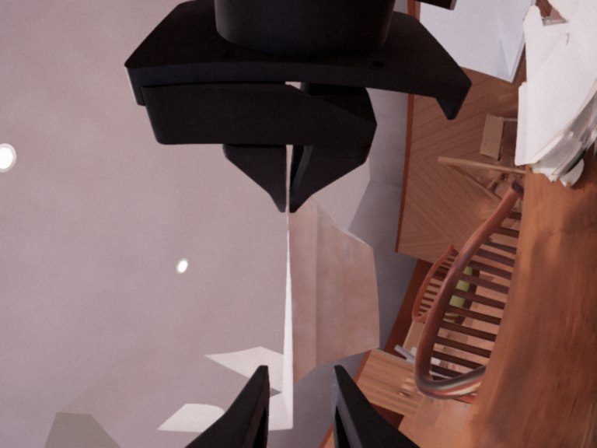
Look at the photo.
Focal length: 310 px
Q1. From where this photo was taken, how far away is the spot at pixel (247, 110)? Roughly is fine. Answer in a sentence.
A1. The camera is separated from the spot at pixel (247, 110) by 8 cm.

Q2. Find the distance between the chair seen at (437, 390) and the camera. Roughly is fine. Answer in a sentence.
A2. The estimated depth of the chair seen at (437, 390) from the camera is 61 cm.

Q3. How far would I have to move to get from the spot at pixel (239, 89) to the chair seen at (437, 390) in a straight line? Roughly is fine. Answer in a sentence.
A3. The spot at pixel (239, 89) and the chair seen at (437, 390) are 77 cm apart.

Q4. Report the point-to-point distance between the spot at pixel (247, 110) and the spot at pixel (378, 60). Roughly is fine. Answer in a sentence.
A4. The spot at pixel (247, 110) and the spot at pixel (378, 60) are 4 cm apart.

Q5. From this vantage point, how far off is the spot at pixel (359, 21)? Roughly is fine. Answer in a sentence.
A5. In this image, the depth of the spot at pixel (359, 21) is roughly 7 cm.

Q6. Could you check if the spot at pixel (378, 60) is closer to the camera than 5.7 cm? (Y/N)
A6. N.

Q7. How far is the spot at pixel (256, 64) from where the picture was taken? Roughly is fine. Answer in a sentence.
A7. The estimated depth of the spot at pixel (256, 64) from the camera is 7 cm.

